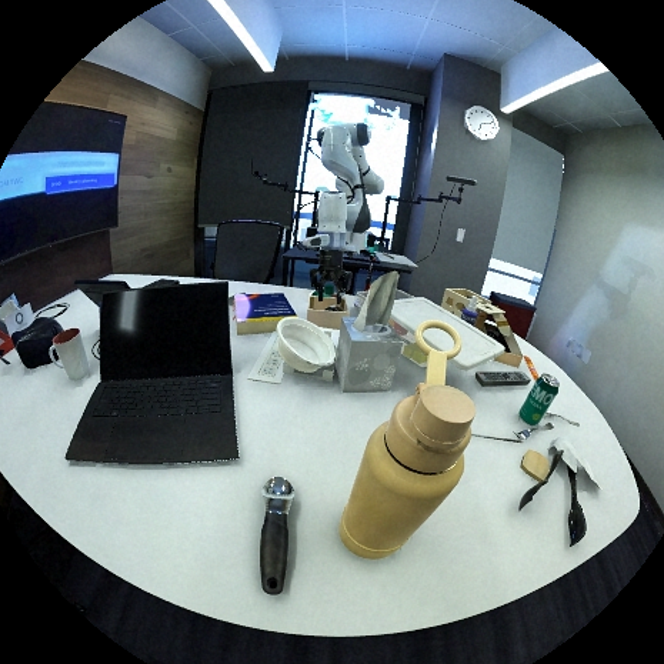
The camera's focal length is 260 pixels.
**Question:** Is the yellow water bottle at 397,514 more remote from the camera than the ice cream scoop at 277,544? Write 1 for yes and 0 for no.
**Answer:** 0

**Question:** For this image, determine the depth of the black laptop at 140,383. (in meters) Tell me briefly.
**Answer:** It's 0.460 m away.

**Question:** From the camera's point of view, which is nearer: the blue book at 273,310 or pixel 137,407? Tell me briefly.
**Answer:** Pixel 137,407, by the look of it.

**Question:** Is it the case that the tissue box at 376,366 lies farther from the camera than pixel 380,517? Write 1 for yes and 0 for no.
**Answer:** 1

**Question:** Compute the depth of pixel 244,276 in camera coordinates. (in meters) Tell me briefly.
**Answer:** About 1.365 m from the camera.

